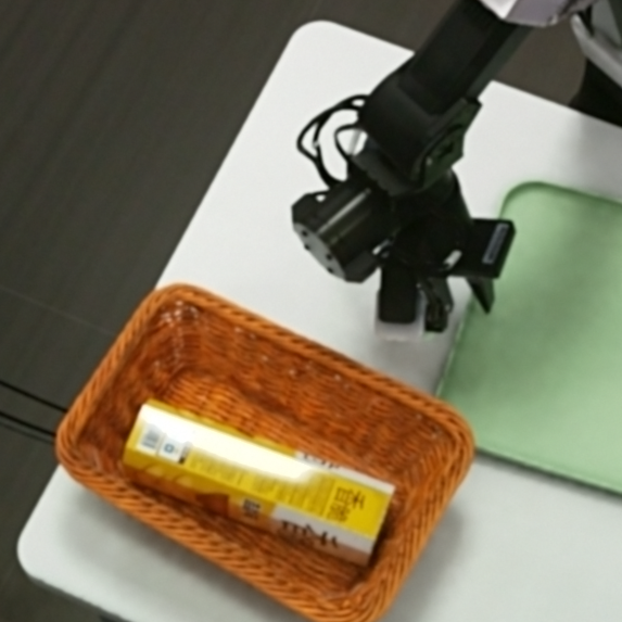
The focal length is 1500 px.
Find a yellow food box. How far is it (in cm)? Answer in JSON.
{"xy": [327, 497], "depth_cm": 117.2}
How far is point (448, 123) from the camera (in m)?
1.03
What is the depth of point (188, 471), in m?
1.18
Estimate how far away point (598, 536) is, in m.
1.22
